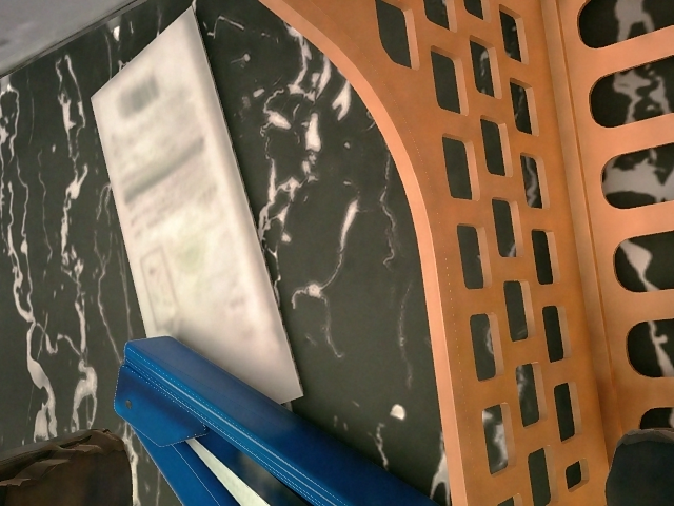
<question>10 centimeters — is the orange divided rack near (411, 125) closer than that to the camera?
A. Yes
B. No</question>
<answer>B. No</answer>
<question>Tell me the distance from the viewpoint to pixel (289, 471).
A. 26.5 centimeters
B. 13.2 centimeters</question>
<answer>A. 26.5 centimeters</answer>
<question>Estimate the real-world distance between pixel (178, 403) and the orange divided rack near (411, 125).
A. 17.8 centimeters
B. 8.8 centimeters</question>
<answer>A. 17.8 centimeters</answer>
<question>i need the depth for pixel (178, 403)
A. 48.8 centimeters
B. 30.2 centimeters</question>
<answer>B. 30.2 centimeters</answer>
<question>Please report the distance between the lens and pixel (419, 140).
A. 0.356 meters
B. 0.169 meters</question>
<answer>B. 0.169 meters</answer>
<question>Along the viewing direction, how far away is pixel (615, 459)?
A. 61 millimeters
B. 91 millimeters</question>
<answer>B. 91 millimeters</answer>
